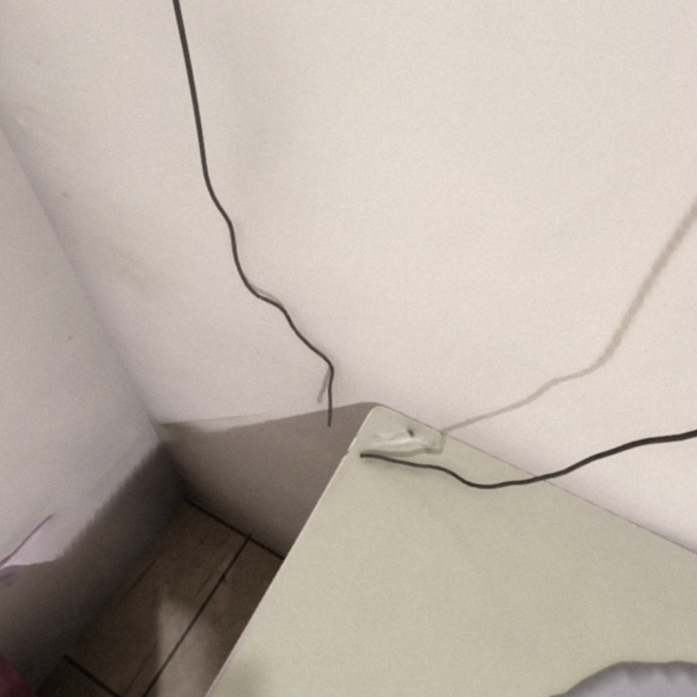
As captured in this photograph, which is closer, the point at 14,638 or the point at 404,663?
the point at 404,663

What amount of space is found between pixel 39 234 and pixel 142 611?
0.795m

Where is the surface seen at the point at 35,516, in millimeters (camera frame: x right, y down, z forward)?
(-449, 241, 743)

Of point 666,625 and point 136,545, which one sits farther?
point 136,545

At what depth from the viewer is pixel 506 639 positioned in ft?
1.220

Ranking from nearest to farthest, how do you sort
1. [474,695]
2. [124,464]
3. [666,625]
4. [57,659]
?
[474,695] → [666,625] → [124,464] → [57,659]

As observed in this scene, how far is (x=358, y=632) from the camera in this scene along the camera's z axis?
14.56 inches

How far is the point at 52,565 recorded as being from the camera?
0.828 metres

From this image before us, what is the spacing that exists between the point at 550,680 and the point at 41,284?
62.0cm

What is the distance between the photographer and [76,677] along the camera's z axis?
95.3cm

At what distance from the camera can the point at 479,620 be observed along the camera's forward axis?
37.9 cm

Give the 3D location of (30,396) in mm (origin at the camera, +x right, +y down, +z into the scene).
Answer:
(-396, 60, 644)

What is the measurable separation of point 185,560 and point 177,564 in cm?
1.7

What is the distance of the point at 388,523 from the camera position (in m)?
0.419

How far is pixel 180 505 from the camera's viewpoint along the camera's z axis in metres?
1.156

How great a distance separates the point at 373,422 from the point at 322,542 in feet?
0.382

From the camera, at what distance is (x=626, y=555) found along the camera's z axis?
41.2 cm
